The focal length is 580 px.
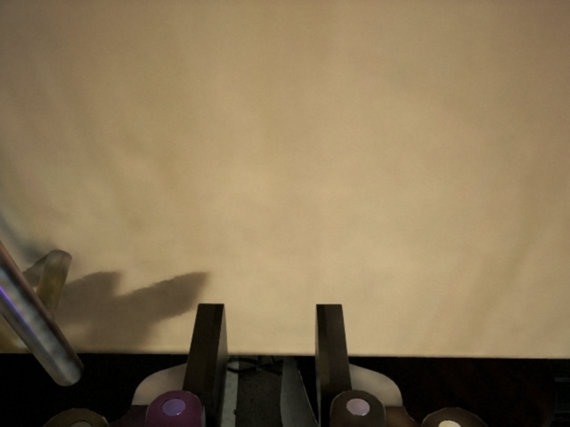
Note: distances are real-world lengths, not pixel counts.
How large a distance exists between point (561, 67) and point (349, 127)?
2.25 inches

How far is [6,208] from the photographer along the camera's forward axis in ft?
0.658

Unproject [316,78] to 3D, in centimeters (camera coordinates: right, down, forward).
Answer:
(0.8, -3.6, 15.5)

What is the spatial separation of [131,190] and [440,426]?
0.121 m

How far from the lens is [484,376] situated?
0.589 metres

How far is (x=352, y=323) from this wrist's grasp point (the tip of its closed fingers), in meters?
0.098

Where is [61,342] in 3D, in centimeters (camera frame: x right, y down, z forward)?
(-8.0, 4.6, 21.1)

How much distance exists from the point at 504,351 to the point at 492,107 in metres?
0.163

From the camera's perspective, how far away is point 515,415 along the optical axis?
56.6 cm

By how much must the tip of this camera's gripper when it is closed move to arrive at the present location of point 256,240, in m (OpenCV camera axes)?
(-0.006, -0.025, 0.041)

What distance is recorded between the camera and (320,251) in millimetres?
218

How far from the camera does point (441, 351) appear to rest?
0.285 m

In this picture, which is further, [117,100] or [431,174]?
[431,174]

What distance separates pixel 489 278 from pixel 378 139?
0.306 feet

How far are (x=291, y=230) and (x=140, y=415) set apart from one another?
0.093 metres

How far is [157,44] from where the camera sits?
0.147m

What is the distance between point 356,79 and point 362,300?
117 mm

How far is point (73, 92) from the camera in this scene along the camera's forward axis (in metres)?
0.160

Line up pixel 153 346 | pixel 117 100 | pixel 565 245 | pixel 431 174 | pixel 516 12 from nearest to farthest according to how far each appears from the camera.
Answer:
pixel 516 12 < pixel 117 100 < pixel 431 174 < pixel 565 245 < pixel 153 346

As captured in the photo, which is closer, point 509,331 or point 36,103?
point 36,103

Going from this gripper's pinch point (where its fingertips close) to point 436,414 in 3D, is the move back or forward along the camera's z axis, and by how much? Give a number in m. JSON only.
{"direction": "back", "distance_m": 0.048}

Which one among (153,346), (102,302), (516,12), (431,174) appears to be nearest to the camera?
(516,12)

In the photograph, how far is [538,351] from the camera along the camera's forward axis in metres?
0.283

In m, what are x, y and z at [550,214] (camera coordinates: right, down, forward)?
(0.091, 0.000, 0.199)

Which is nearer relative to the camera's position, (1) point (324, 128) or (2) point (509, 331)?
(1) point (324, 128)

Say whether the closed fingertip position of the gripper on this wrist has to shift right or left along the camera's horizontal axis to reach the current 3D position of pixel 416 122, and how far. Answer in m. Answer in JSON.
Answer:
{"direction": "right", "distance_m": 0.041}

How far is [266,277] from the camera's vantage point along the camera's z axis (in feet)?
0.767
